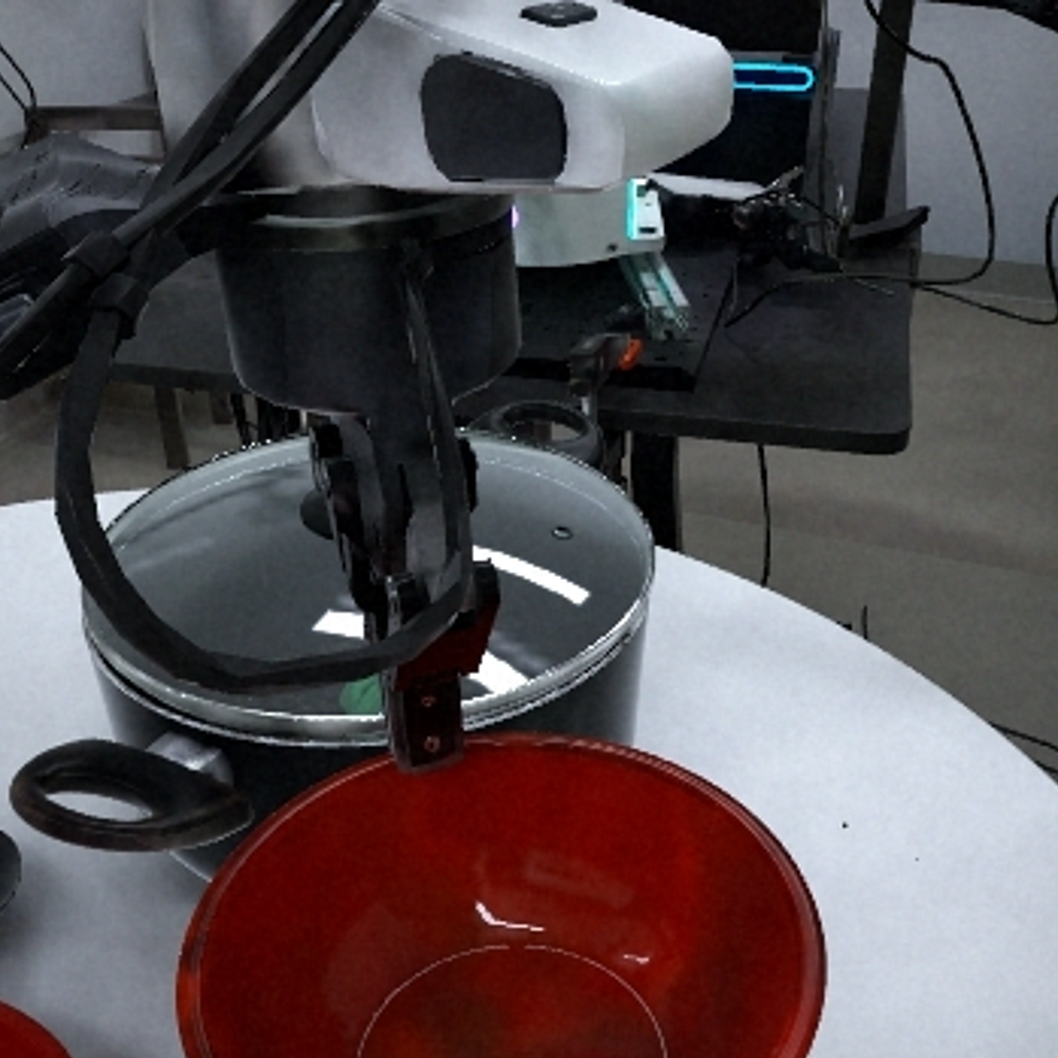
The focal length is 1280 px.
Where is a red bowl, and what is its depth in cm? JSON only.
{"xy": [422, 932], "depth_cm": 38.9}
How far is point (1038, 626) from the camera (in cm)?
205.2
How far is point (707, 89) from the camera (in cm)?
26.9
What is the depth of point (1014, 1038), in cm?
47.5
